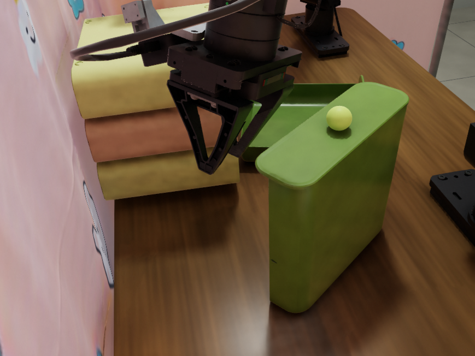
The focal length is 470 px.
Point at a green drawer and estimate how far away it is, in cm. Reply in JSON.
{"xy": [320, 210], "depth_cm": 43.3}
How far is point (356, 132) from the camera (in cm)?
45.5
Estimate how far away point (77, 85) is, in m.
0.555
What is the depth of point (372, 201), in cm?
53.1
